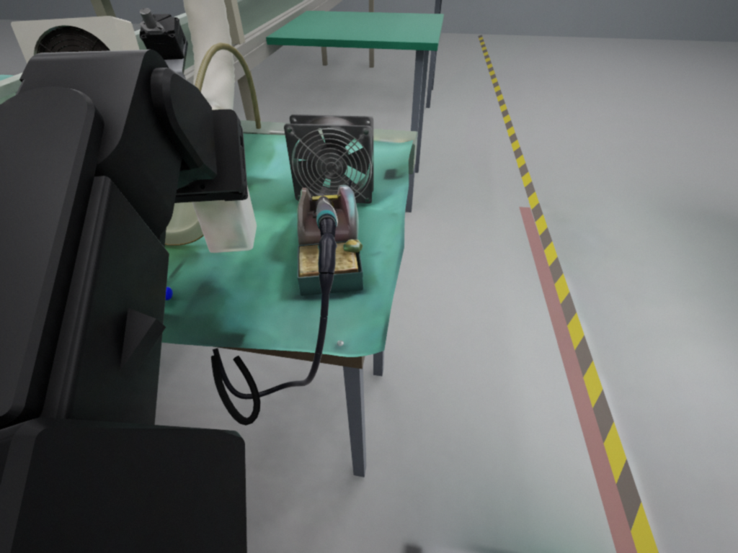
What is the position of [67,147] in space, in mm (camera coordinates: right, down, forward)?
(-122, -52, 158)

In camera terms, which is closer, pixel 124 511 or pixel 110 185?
pixel 124 511

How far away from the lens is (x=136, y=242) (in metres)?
0.18

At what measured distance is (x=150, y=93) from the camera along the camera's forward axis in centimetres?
21.0

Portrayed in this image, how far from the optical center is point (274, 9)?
73.09 inches

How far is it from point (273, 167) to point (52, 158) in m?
0.58

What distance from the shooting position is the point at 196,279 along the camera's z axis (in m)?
0.50

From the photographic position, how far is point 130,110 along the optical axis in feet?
0.62

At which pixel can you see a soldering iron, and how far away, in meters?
[321, 205], 0.428 meters

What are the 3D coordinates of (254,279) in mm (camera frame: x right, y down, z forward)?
(-146, 4, 497)

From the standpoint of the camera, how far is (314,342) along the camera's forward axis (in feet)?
1.39

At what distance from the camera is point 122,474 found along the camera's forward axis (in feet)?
0.34

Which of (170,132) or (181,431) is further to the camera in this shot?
(170,132)

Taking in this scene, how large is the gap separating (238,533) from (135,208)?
0.513 feet

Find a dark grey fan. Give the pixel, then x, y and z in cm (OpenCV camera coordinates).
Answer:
[326,154], at (-6.3, -18.0, 57.2)

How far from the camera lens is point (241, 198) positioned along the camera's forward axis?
0.34m

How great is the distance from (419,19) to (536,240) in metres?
1.07
